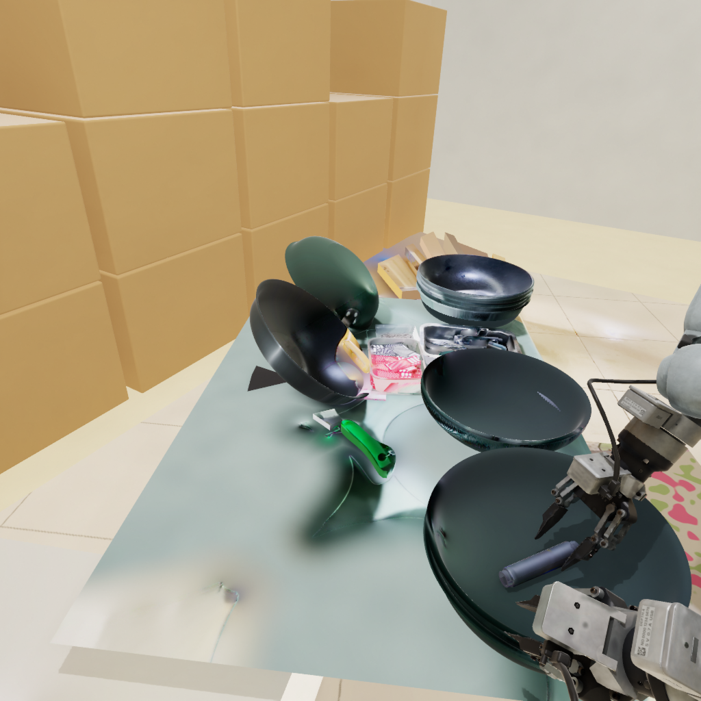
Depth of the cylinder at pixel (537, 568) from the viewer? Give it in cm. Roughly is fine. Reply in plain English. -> It's about 68 centimeters away.
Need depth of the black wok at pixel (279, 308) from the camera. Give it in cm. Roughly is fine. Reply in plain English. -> Estimated at 120 centimeters.
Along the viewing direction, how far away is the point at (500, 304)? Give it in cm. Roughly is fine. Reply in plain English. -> Looks like 132 centimeters.
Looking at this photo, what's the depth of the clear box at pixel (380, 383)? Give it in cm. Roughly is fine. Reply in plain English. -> Somewhere near 112 centimeters.
